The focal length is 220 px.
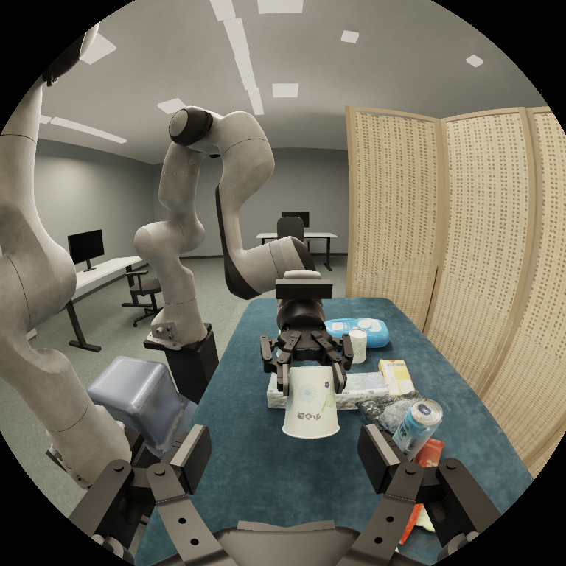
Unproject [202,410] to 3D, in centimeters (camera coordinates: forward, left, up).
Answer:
(41.5, 18.1, -28.7)

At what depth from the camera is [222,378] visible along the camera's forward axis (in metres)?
0.527

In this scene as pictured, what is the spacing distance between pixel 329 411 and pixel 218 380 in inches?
15.27

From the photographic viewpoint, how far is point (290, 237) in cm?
42.8

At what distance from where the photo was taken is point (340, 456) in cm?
30.5

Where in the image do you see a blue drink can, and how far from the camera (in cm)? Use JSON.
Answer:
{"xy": [408, 432], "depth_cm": 23.4}

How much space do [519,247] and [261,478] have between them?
1.114 m

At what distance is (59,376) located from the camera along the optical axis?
165 millimetres

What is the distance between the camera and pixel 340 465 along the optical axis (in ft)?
0.941

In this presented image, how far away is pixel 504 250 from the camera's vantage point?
1.887ft

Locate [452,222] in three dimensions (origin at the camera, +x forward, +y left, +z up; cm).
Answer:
(81.4, -81.9, 29.0)

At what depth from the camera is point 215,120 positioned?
380mm

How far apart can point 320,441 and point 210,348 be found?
51.8cm

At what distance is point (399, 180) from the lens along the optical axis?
2.856 ft

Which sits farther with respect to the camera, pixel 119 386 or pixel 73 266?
pixel 119 386

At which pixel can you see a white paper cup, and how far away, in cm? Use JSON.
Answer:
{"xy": [306, 396], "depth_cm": 22.2}

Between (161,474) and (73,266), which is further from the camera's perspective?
(73,266)

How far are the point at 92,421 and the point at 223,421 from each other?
26.7 cm

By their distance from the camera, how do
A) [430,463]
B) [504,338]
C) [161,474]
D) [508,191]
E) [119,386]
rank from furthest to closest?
[504,338]
[508,191]
[119,386]
[430,463]
[161,474]
